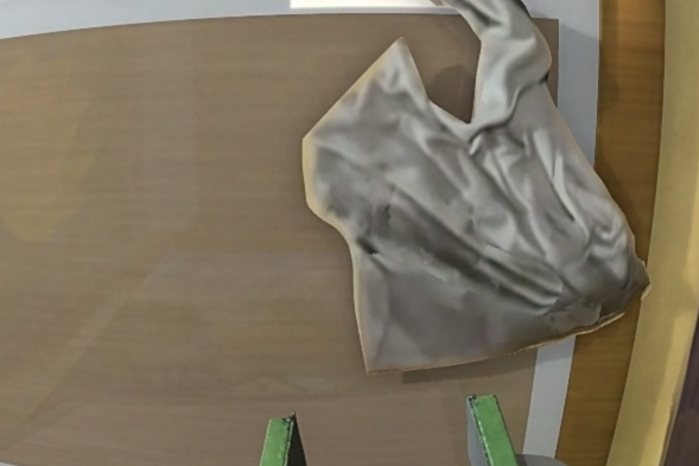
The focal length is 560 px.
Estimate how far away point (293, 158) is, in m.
0.234
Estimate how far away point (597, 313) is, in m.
0.240
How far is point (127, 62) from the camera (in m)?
0.222
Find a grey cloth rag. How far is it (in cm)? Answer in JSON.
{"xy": [456, 259], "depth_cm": 22.7}
